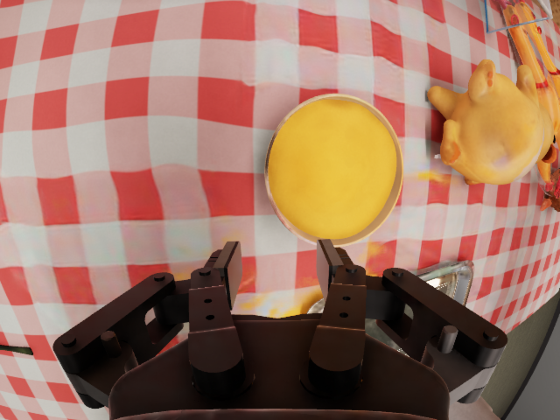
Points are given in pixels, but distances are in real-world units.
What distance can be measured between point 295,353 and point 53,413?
447 mm

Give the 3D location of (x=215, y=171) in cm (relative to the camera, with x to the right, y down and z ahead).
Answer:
(-5.5, -3.3, 23.6)

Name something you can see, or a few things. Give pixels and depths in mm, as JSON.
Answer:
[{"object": "yellow chick toy", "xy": [492, 120], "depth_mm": 208}, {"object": "beige bowl", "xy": [387, 210], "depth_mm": 224}, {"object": "yellow bowl filling", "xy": [318, 224], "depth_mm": 220}]

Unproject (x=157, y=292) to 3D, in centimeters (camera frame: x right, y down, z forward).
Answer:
(-4.5, 3.0, 9.4)

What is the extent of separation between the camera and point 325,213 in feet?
0.718

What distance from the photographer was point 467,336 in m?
0.062

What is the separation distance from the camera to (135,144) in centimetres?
21.3

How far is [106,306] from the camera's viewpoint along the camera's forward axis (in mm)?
81

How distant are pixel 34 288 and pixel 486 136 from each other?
18.98 inches

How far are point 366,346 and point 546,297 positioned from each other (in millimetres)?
861

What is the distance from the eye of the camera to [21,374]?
8.36 inches

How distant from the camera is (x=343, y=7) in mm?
231

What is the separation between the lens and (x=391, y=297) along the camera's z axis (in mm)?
101

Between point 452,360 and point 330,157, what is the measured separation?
0.549 feet

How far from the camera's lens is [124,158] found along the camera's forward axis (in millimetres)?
213

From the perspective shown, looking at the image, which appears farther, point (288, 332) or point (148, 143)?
point (148, 143)

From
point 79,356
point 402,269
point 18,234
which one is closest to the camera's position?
point 79,356

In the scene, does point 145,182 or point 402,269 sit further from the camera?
point 145,182
